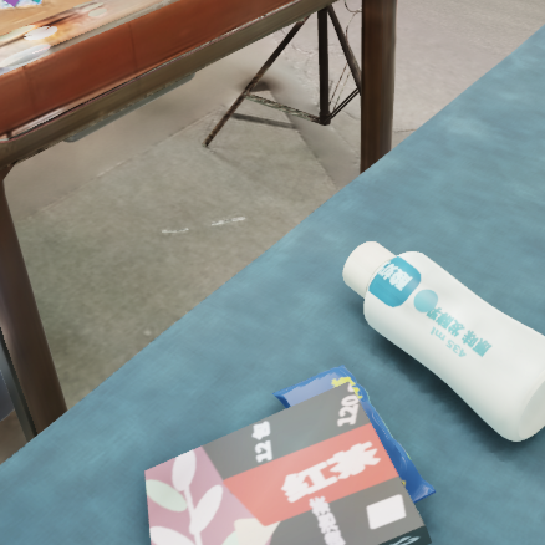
[INFO] the white bottle at pixel (x=400, y=291) camera distance: 0.52m.
[INFO] the point at (x=395, y=319) depth: 0.53m.
[INFO] camera range to the point at (x=234, y=283): 0.63m.
[INFO] camera depth of the point at (x=513, y=173): 0.72m.
[INFO] direct distance the white bottle at pixel (x=400, y=291)–the point at (x=419, y=151): 0.27m.
[INFO] the point at (x=468, y=249) depth value: 0.64m.
[INFO] the point at (x=515, y=451) ↔ the point at (x=395, y=319) distance: 0.11m.
[INFO] sensor-to-point at (x=419, y=151) distance: 0.75m.
